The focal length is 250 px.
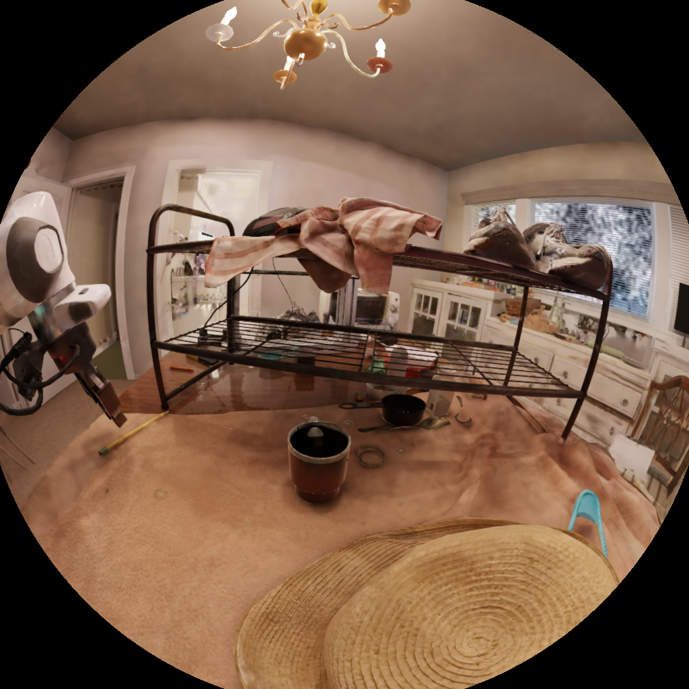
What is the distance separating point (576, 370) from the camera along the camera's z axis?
1054 millimetres

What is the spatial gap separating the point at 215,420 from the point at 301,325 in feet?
1.041

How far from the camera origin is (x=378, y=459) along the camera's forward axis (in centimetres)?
36.5

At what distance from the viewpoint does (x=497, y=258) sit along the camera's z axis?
293 millimetres

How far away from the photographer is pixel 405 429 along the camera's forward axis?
442 mm

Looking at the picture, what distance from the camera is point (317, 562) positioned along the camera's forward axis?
17.1 cm

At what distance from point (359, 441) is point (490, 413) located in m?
0.313

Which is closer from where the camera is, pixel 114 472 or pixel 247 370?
pixel 114 472

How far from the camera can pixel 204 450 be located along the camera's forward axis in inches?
12.96

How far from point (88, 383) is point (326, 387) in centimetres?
50.8

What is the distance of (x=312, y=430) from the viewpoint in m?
0.308

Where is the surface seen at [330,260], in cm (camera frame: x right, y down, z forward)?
(-1.6, -9.6, 27.6)

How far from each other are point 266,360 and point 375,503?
0.248m

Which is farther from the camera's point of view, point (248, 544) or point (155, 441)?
point (155, 441)

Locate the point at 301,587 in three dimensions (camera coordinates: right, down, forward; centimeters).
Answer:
(-3.6, 20.6, 14.1)

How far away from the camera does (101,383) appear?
0.217 meters

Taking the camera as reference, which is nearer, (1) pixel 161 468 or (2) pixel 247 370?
(1) pixel 161 468
